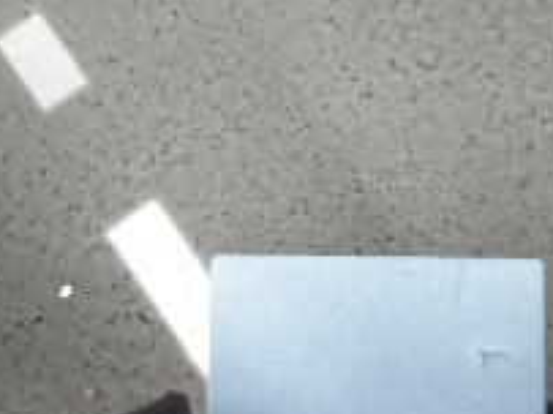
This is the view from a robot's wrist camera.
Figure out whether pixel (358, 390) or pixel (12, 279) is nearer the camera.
pixel (358, 390)
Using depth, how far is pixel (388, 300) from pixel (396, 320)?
about 0.3 cm
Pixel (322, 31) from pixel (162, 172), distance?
about 8.5 cm
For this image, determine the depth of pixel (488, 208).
about 19.4 cm
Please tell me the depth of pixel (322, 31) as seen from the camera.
about 21.9 cm
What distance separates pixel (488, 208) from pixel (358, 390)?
about 13.7 cm
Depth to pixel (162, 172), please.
about 21.3 cm
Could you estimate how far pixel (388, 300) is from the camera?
about 8.3 cm
